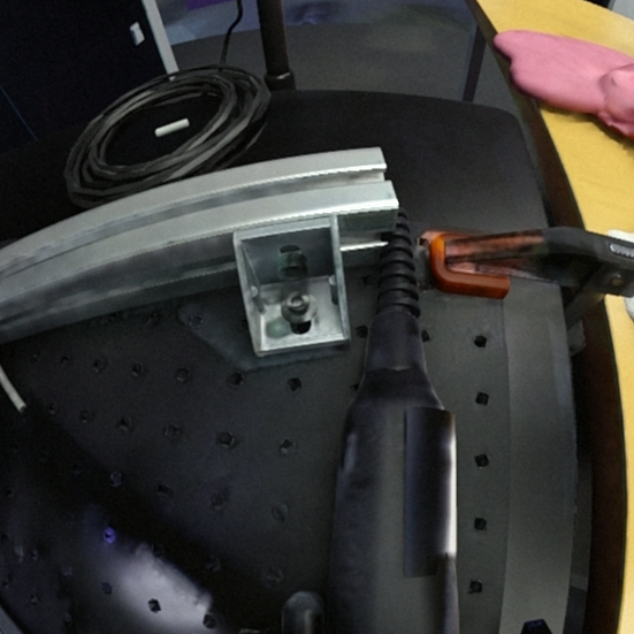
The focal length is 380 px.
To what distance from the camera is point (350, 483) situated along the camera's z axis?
0.10 meters

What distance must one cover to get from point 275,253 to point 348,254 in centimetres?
3.3

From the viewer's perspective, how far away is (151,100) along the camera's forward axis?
0.28m

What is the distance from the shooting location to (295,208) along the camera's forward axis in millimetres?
141

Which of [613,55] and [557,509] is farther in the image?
[613,55]

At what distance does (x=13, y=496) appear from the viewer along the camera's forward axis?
5.46 inches

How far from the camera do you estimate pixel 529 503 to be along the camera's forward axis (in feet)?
0.42

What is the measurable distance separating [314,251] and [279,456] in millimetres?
81

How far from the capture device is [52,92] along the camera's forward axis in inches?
41.33

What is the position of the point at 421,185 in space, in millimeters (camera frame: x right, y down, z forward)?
(60, -80, 211)

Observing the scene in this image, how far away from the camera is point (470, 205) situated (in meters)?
0.20

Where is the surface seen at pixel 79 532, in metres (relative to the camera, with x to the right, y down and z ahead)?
(-0.112, 0.092, 0.129)

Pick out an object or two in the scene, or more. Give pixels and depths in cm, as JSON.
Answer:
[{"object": "pink cloth", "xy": [545, 77], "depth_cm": 25.2}]

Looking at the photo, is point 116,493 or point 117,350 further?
point 117,350

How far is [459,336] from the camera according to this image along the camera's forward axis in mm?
152

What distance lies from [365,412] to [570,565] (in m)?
0.12

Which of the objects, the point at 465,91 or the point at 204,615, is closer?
the point at 204,615

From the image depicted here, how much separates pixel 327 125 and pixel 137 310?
0.18 m
